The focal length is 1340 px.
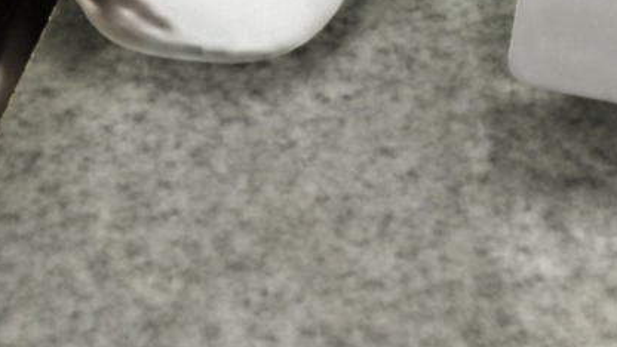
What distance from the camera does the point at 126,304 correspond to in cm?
21.5

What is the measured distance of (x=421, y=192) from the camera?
0.747 feet

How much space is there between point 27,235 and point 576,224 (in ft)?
0.30

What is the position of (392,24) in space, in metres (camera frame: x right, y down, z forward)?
(0.016, -0.028, 0.252)

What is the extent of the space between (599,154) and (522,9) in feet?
0.15

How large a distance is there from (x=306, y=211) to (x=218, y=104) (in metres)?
0.03

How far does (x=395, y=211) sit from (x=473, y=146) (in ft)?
0.07

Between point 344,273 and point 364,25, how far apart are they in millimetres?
56

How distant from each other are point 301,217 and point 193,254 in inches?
0.75

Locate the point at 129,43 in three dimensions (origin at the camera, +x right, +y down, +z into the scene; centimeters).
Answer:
(-3.2, -2.3, 24.0)

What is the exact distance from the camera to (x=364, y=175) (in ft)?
0.76

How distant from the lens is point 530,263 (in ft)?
0.72

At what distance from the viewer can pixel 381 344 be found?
21.0 cm

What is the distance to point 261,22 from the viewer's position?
0.747 feet

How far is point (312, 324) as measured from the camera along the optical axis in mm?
212

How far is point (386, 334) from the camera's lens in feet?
0.69

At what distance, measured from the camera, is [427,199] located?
227 millimetres

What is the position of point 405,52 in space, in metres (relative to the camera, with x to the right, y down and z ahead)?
(0.018, -0.022, 0.247)
